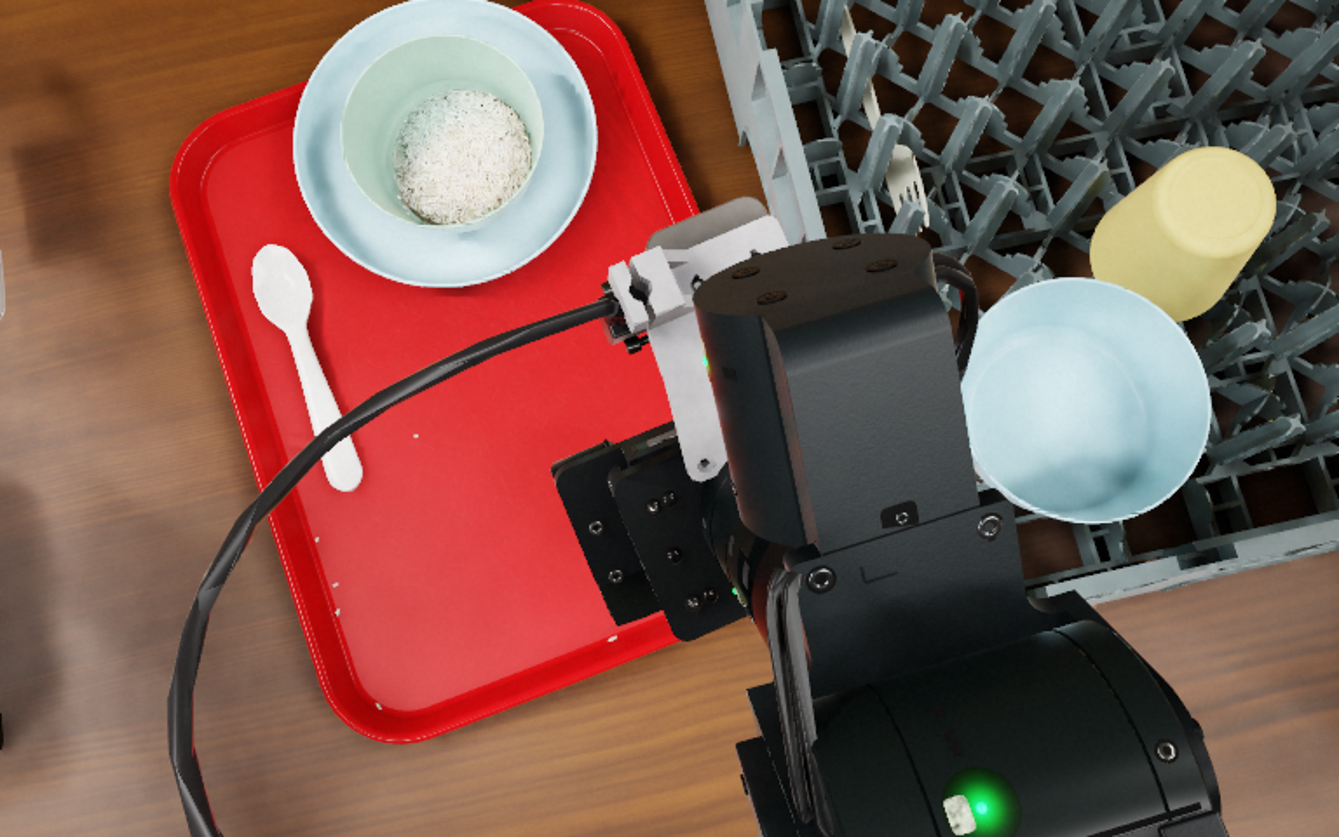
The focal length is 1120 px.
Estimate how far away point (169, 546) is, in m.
0.667
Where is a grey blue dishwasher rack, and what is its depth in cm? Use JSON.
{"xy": [759, 75], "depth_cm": 63.8}
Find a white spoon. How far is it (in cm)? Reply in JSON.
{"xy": [293, 288], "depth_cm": 69.3}
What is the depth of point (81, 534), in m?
0.669
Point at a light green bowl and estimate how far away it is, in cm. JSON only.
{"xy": [461, 60], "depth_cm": 68.3}
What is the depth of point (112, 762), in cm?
63.9
